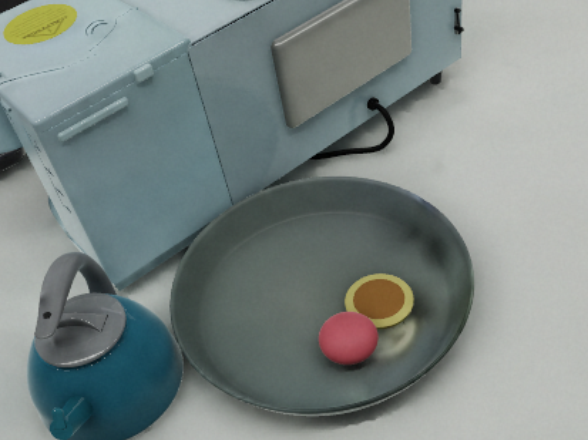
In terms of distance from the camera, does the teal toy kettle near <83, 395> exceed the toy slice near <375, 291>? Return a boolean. False
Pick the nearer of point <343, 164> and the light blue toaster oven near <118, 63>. light blue toaster oven near <118, 63>
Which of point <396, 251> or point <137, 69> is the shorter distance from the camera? point <137, 69>
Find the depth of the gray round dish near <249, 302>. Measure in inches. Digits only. 25.5
